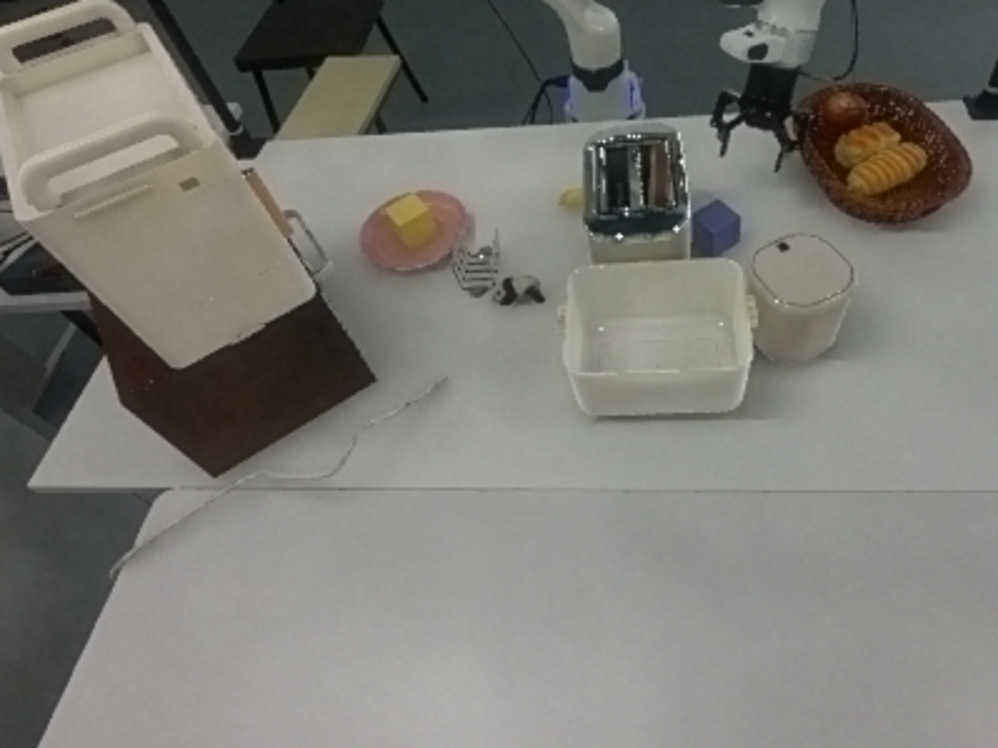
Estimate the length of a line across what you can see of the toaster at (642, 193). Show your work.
True size ~ 15.6 cm
Edges: (582, 193), (690, 193)
Size in the image = 690 - 582 = 108 px
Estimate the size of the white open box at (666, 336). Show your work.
True size ~ 25.1 cm
Edges: (562, 340), (749, 333)
Size in the image = sqrt((749 - 562)**2 + (340 - 333)**2) = 187 px
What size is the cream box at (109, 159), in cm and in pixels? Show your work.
True size ~ 45.1 cm
Edges: (12, 25), (241, 340)
Size in the image = sqrt((241 - 12)**2 + (340 - 25)**2) = 389 px
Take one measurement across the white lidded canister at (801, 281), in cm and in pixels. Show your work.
True size ~ 18.4 cm
Edges: (801, 233), (801, 362)
Size in the image = 362 - 233 = 129 px
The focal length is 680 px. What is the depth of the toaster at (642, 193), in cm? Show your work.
Depth = focal length * true size / size in the image = 680 * 15.6 / 108 = 98.2 cm
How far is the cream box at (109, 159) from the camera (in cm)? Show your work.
Depth = focal length * true size / size in the image = 680 * 45.1 / 389 = 78.8 cm
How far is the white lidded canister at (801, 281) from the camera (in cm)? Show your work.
Depth = focal length * true size / size in the image = 680 * 18.4 / 129 = 97.0 cm
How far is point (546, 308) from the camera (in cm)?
111.1
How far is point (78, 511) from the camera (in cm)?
144.9
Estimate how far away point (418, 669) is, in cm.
79.5
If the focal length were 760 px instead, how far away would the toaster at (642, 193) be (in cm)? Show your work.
Depth = focal length * true size / size in the image = 760 * 15.6 / 108 = 109.8 cm
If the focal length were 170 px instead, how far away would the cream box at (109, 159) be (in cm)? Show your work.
Depth = focal length * true size / size in the image = 170 * 45.1 / 389 = 19.7 cm
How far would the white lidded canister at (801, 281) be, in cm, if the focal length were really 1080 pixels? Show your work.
Depth = focal length * true size / size in the image = 1080 * 18.4 / 129 = 154.0 cm
